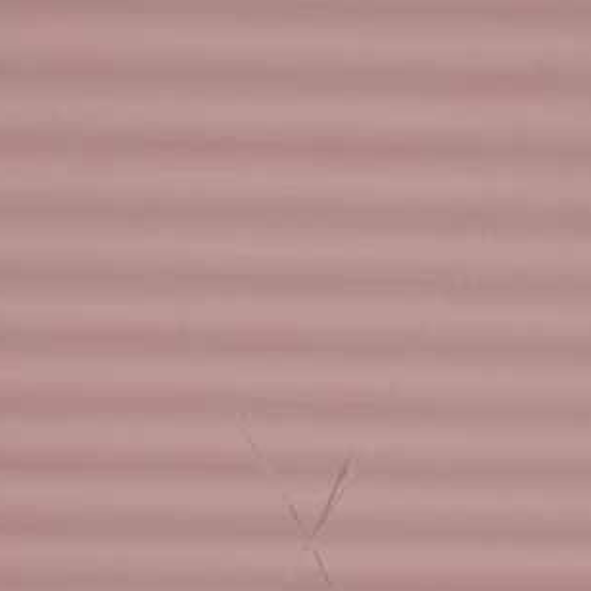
Give the depth of pixel (x=430, y=490) relative to the camera.
5.8 inches
At what distance from the camera does pixel (x=574, y=265) appear?
5.5 inches
What's the camera depth reading for pixel (x=338, y=463)?
5.7 inches
What's the camera depth reading for pixel (x=137, y=496)?
5.8 inches
Distance of pixel (x=340, y=198) from the lens?
5.5 inches
Estimate the distance from the camera to pixel (x=175, y=231).
5.6 inches
Camera distance of pixel (x=25, y=501)?
5.9 inches
If you measured straight from pixel (x=175, y=231) to pixel (x=574, y=265) with a ruler, what would you get?
1.5 inches
